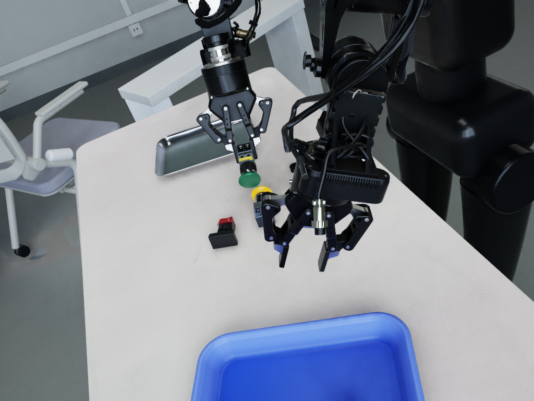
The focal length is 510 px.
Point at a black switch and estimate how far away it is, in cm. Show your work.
Pixel: (229, 235)
Edge pixels: (209, 234), (234, 231)
Apparent size = √((234 − 209)² + (234 − 231)²) = 25 px
True size ≈ 4.7 cm
Distance = focal length × true size / apparent size = 510 × 4.7 / 25 = 95.9 cm
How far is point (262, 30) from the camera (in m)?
1.907
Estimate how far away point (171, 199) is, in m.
1.077
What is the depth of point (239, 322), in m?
0.768
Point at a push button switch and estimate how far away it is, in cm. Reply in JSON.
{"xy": [245, 155], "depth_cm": 89.9}
